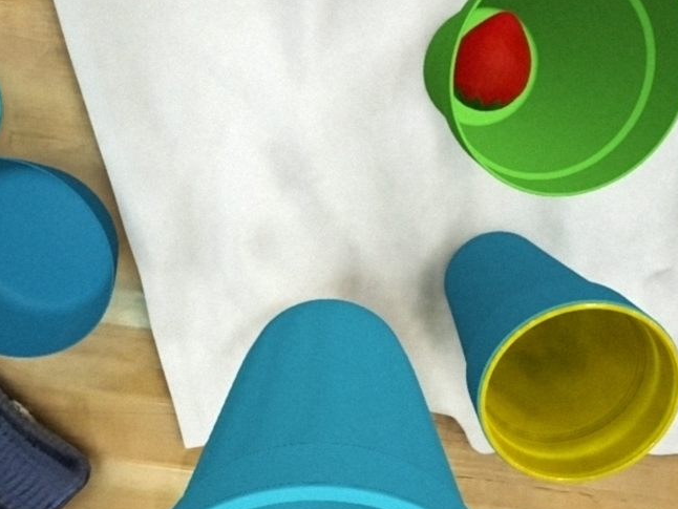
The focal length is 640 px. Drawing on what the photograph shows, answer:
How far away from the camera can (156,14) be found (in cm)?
36.4

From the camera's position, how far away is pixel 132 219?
38.4cm

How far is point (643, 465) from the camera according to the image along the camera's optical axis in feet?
1.512

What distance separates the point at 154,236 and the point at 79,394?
138mm

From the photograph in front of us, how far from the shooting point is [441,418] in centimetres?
44.7

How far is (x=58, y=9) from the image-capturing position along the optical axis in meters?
0.356

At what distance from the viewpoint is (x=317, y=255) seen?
395 mm

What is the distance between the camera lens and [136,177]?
0.379 m

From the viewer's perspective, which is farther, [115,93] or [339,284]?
[339,284]

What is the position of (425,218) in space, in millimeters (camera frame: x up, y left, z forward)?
(22, -53, 395)

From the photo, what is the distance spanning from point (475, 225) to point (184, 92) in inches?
7.64

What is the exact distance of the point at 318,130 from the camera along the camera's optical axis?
1.199 feet

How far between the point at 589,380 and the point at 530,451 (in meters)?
0.060

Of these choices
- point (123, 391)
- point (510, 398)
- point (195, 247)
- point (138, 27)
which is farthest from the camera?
point (123, 391)

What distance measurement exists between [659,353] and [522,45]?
167 millimetres

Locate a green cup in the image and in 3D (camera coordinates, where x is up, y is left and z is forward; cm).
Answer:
[621, 49], at (8.7, -12.0, 27.6)

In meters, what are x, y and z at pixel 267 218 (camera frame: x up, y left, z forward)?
(0.022, 0.044, 0.392)

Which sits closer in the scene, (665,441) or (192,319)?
(192,319)
